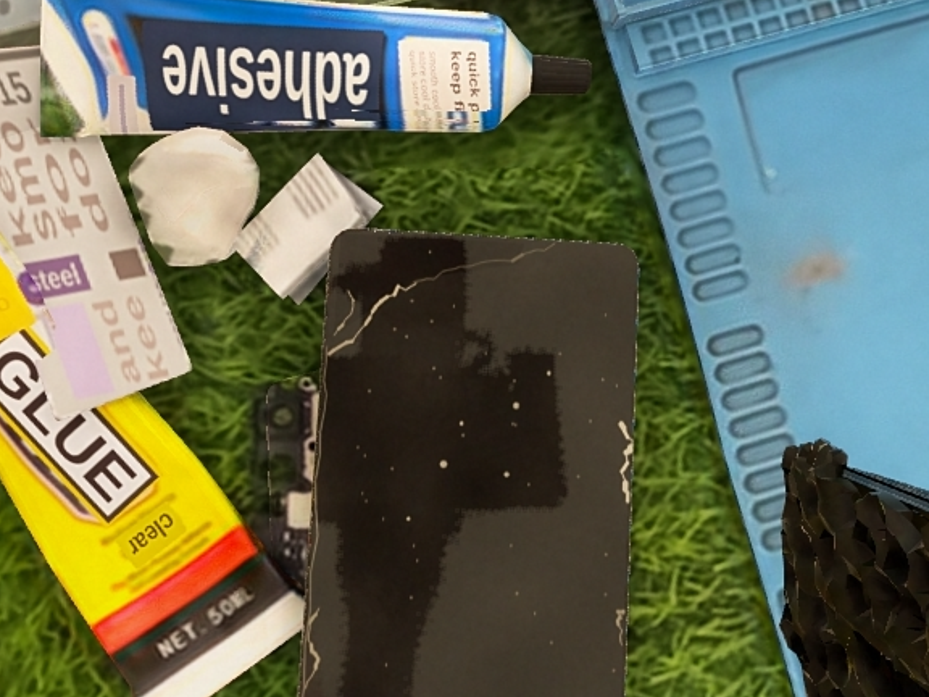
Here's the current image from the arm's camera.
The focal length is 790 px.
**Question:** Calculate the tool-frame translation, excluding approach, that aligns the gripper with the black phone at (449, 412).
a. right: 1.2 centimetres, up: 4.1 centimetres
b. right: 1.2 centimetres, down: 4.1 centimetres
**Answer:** b

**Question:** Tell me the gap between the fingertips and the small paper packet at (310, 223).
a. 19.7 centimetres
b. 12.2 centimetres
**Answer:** b

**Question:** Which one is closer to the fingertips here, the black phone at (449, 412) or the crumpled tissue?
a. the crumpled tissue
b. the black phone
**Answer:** b

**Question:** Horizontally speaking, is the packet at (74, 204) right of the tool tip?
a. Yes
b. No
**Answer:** b

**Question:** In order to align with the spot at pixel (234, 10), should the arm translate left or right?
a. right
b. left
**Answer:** b

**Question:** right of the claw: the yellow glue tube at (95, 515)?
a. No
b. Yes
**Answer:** a

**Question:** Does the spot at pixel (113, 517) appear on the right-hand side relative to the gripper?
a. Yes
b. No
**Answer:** b

